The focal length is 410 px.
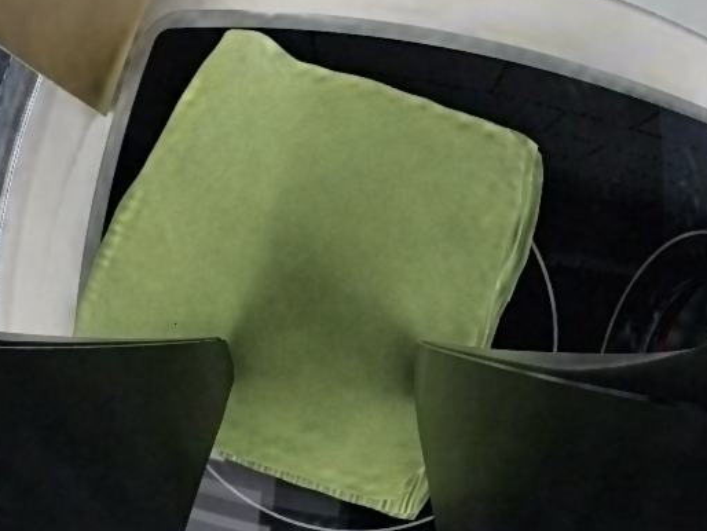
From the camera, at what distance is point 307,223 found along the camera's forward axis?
9.3 cm

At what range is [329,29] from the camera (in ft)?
0.33

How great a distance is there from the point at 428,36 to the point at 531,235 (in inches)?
2.41

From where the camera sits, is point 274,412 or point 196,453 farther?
point 274,412

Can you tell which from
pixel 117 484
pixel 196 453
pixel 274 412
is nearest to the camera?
pixel 117 484

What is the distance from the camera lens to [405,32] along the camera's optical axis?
0.10 meters

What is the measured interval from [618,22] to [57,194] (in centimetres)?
19.6

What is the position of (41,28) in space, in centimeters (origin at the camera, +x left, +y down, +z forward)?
(7.7, -5.5, 6.8)

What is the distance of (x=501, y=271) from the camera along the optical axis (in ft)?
0.31

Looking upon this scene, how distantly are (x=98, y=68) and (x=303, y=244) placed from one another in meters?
0.08

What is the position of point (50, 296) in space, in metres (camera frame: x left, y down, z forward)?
(0.095, 0.012, 0.105)

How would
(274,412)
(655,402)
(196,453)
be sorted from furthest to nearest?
(274,412) > (196,453) > (655,402)

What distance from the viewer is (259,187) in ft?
0.30

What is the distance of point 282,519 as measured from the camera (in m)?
0.10

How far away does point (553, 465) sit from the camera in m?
0.03

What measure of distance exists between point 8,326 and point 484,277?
14.8 centimetres

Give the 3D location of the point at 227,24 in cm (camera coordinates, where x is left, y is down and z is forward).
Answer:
(3.7, -6.9, 10.2)

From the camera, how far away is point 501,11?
0.10 meters

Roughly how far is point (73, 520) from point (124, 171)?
3.68 inches

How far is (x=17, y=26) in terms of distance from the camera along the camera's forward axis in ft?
0.20

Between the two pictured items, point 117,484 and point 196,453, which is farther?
point 196,453

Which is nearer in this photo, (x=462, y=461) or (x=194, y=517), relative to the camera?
(x=462, y=461)

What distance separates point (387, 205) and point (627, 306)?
0.07 m
